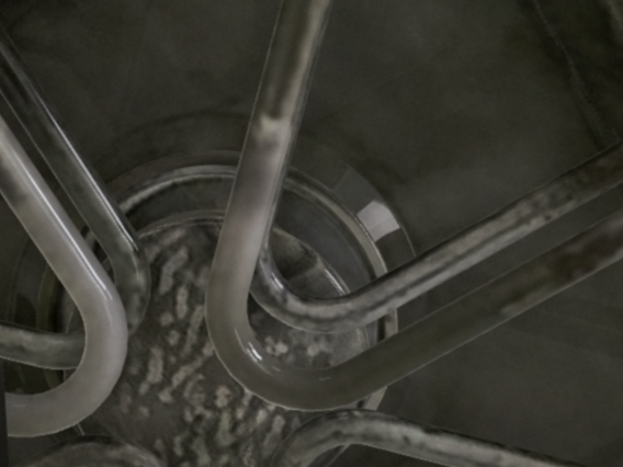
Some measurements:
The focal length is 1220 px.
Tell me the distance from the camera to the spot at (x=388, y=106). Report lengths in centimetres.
27.6
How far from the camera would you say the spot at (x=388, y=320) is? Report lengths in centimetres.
28.0
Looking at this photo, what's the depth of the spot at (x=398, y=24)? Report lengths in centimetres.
27.1
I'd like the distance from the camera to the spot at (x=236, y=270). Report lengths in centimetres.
19.2
